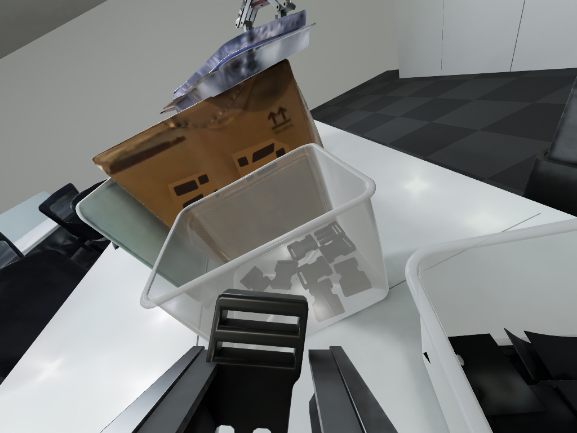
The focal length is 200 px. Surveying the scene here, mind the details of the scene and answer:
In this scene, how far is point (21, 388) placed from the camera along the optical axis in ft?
1.536

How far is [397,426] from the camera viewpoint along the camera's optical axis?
20.9 cm

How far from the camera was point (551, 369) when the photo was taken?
172 millimetres

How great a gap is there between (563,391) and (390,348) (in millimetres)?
134

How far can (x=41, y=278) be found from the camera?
897 mm

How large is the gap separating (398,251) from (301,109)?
303 millimetres

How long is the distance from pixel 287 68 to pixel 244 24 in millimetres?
272

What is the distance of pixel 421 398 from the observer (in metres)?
0.216

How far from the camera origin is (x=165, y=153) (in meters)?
0.353

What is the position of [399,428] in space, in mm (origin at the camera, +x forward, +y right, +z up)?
(207, 113, -215)

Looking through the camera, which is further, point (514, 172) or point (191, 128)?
point (514, 172)

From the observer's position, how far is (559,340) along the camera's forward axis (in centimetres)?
18.9

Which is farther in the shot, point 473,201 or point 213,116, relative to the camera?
point 473,201

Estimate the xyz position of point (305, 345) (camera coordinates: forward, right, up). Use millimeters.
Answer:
(299, 25, -190)

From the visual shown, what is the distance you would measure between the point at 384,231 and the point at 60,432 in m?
0.672

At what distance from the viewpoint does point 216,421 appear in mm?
61
